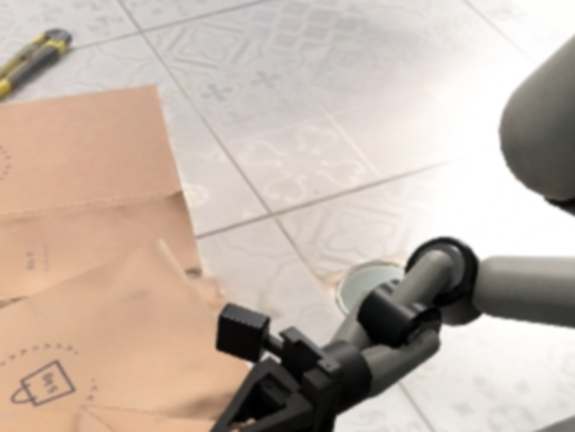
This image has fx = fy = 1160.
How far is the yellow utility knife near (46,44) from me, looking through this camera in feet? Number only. 5.9
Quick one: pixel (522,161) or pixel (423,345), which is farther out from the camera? pixel (423,345)
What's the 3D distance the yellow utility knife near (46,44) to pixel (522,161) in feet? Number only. 4.1
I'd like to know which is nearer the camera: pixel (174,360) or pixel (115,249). pixel (174,360)
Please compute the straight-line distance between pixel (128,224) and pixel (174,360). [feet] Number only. 1.1
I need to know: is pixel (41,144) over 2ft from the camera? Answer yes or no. Yes.
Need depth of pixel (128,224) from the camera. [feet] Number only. 4.9
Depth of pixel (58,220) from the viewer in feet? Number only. 5.0
